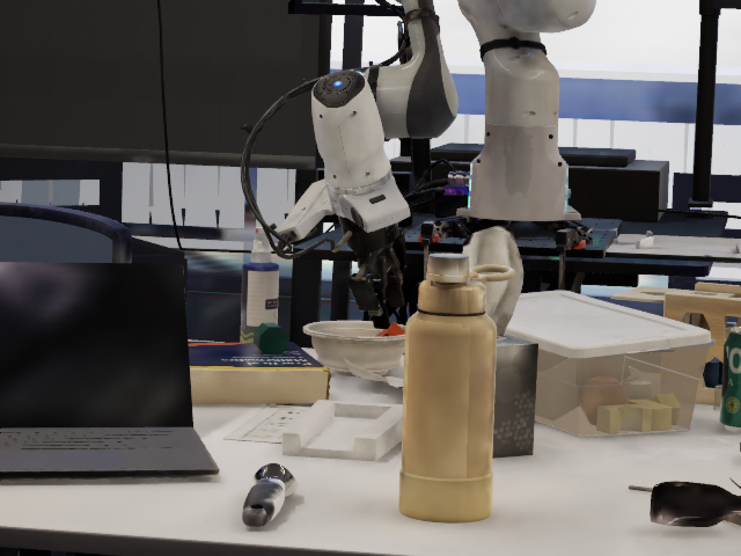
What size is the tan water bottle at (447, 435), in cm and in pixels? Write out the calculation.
True size ≈ 20.5 cm
Edges: (444, 523), (452, 314)
Size in the image = √((452 - 444)² + (523 - 314)²) = 209 px
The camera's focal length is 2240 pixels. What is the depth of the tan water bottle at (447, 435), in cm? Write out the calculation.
Distance = focal length · true size / size in the image = 2240 · 20.5 / 209 = 219.7 cm
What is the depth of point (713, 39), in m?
3.94
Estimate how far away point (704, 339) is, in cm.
264.8
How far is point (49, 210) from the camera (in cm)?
360.3
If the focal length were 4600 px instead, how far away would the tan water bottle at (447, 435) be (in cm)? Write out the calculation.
Distance = focal length · true size / size in the image = 4600 · 20.5 / 209 = 451.2 cm
